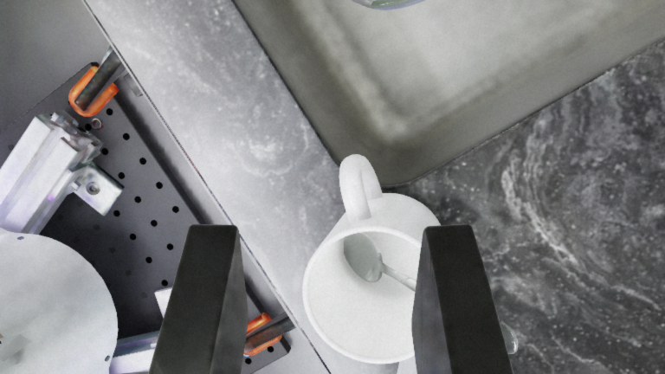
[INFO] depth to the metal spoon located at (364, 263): 0.43 m
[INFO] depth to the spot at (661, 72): 0.39 m
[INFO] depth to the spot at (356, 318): 0.41 m
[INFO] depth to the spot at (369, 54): 0.56 m
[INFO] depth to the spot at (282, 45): 0.47 m
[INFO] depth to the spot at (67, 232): 0.61 m
